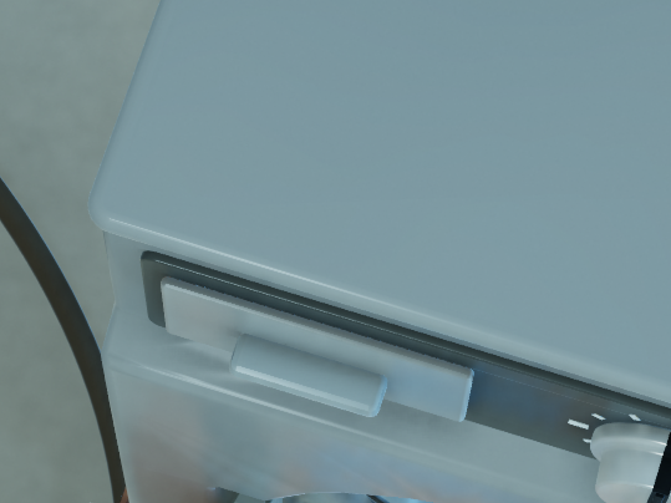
distance camera the washing machine dial at pixel x=638, y=474
I need it in cm. Round it. Tell me briefly.
=> Estimated at 95 cm.
What distance separates the washing machine soap drawer at pixel x=354, y=362 from the camera (cm)? Round it. Tell me briefly.
=> Roughly 97 cm.
Find the distance between point x=403, y=145 and the camera. I need it in cm. Round it. Tell me briefly.
=> Around 94 cm.
distance from camera to point x=430, y=433 (cm)? Round it. Tell me briefly.
=> Depth: 101 cm.
Is it point x=548, y=133 or point x=294, y=487 that's closer to the camera? Answer in a sentence.
=> Point x=548, y=133 sits closer.
camera to point x=324, y=401 distance pls
I need it in cm. Round it. Tell me briefly.
=> About 97 cm from the camera.
I need to know: is point x=127, y=229 over 130 cm from the camera?
=> nope
